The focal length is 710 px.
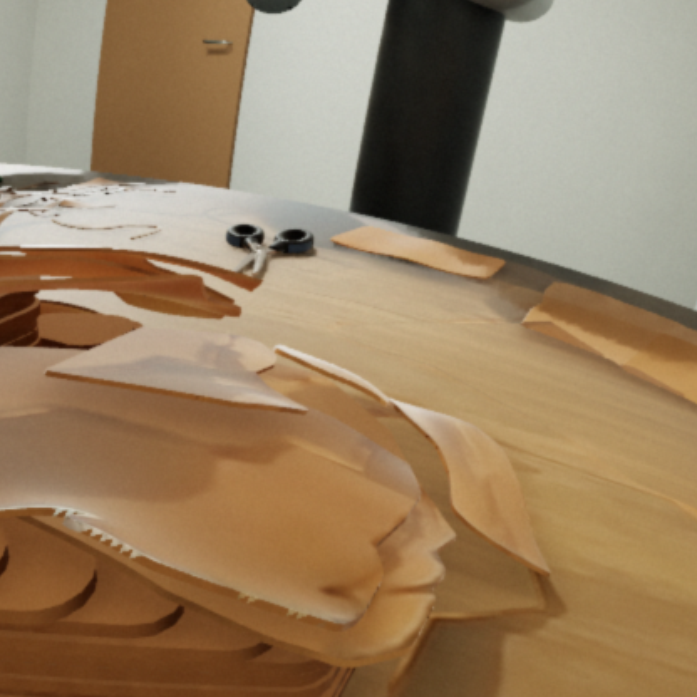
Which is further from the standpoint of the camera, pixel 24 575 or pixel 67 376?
pixel 67 376

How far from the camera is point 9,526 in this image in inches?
5.28

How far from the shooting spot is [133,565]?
0.391 ft

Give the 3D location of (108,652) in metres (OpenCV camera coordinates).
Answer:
(-0.046, 0.054, 0.118)

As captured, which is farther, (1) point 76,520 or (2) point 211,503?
(2) point 211,503

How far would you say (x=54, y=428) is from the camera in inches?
5.66

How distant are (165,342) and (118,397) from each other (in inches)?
1.89

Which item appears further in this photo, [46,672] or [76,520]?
[46,672]

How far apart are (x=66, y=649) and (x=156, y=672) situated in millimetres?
18

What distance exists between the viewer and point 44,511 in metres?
0.099

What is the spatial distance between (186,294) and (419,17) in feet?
2.029

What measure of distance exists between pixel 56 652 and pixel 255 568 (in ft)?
0.143

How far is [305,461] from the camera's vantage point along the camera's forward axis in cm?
17.4

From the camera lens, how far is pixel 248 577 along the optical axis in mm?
112

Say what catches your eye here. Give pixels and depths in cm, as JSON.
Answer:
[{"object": "large orange leather sheet", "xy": [694, 359], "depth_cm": 42.4}]

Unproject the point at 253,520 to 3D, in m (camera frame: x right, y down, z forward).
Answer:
(-0.019, 0.033, 0.137)

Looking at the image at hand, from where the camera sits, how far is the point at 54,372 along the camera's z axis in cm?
15.5

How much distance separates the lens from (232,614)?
118 mm
